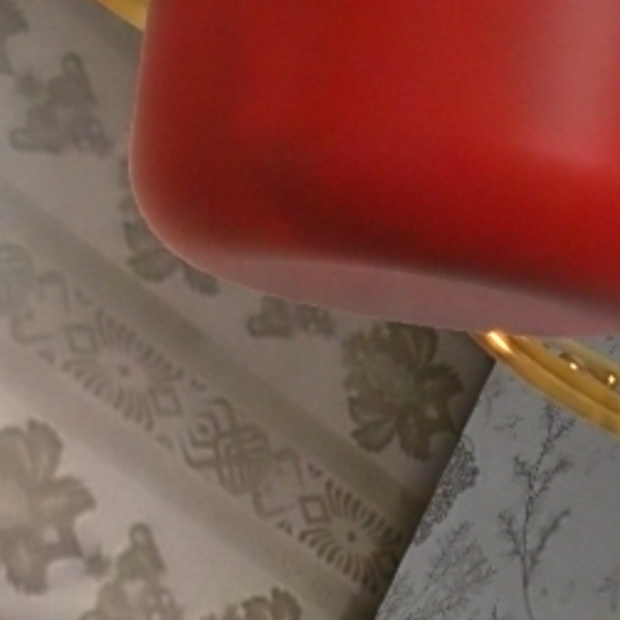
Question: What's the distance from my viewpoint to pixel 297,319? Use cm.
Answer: 64.8

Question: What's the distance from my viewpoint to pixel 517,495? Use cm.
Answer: 61.0

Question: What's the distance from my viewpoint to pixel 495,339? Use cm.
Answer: 29.3

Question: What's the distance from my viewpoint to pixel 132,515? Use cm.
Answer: 59.9

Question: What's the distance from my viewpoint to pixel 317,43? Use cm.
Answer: 14.9

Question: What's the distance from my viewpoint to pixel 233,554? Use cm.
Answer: 62.6

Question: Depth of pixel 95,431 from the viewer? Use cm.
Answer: 59.1

